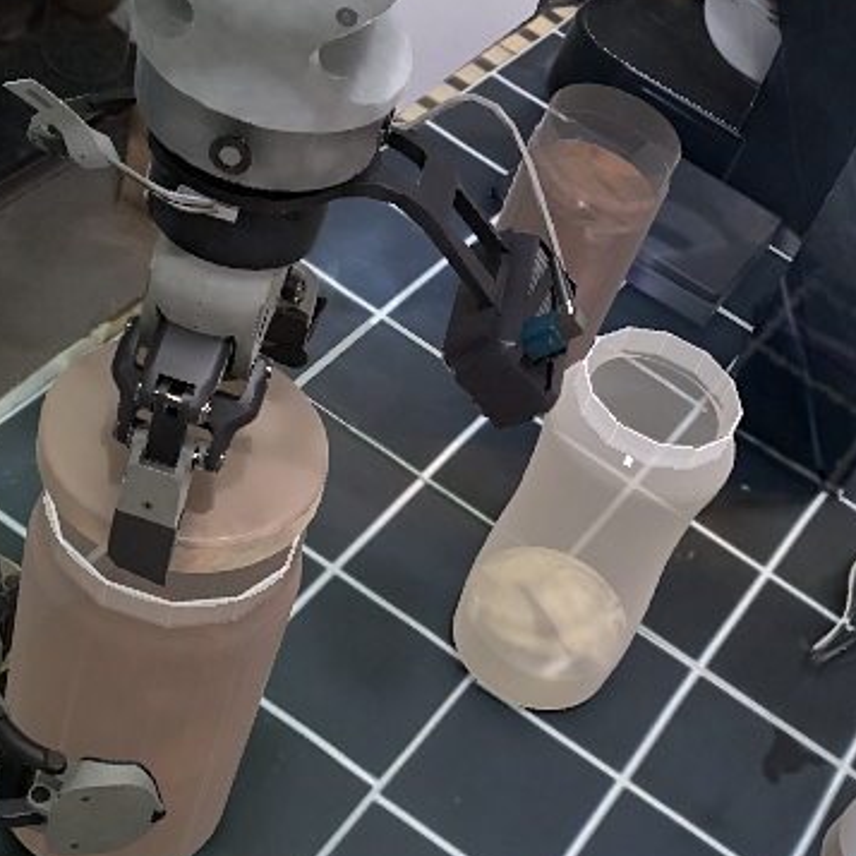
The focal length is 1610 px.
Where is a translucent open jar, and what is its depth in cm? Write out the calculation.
Pixel: (552, 576)
Endpoints: (514, 702), (685, 341)
Span in pixels = sqrt((685 - 514)**2 + (702 - 341)**2) = 399 px
Physical span ~ 21.4 cm
Depth = focal length * physical span / span in pixels = 1610 * 21.4 / 399 = 86.4 cm
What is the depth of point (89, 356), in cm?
60.4
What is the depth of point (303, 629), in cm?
86.7
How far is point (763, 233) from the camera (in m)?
1.164
